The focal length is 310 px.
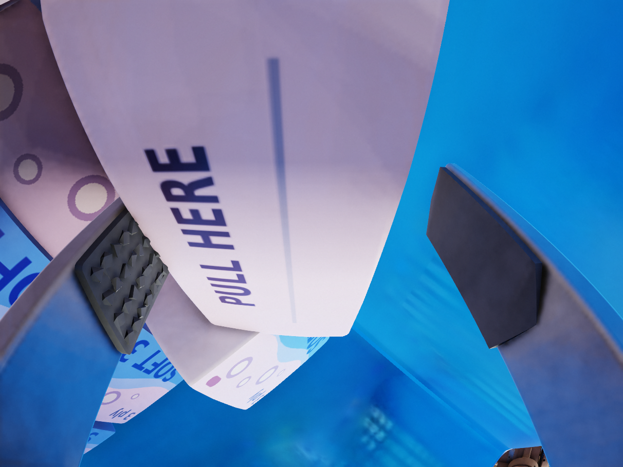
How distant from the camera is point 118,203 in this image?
6.0cm

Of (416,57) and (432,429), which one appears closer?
(416,57)

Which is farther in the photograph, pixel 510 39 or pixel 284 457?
pixel 284 457

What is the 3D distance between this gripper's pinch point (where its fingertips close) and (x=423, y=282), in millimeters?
112

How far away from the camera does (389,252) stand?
0.179 metres

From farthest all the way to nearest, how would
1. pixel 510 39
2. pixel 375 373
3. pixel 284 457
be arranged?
1. pixel 375 373
2. pixel 284 457
3. pixel 510 39

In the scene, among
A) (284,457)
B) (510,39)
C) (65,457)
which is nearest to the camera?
(65,457)

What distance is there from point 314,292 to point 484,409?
236mm

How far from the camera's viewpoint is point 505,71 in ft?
0.241

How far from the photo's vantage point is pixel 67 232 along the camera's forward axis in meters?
0.082

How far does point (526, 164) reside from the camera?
87 mm

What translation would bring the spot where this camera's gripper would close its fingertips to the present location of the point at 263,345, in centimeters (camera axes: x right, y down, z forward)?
(-2.0, 5.9, 3.6)

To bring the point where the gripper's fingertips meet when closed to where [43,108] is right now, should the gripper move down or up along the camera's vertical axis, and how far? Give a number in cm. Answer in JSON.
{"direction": "up", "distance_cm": 2.3}

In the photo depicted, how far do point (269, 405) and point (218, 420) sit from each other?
0.048 meters

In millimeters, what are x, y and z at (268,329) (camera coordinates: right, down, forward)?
(-16, 36, 111)

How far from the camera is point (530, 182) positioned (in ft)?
0.295

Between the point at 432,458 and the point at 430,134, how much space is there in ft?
0.923

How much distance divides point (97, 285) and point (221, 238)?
0.091 feet

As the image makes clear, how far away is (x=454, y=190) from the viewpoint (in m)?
0.076

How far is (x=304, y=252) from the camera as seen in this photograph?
0.218ft

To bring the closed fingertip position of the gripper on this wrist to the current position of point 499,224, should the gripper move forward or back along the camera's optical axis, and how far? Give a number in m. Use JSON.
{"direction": "back", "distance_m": 0.035}

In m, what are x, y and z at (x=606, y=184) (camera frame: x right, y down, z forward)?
(0.097, -0.016, 0.066)

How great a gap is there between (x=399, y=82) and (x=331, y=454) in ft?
0.918

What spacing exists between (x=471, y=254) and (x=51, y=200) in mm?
122

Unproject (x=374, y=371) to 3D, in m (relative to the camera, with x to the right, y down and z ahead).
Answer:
(0.058, 0.128, 0.260)

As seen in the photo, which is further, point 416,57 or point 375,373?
point 375,373

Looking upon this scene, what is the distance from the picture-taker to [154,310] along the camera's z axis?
11.6 cm
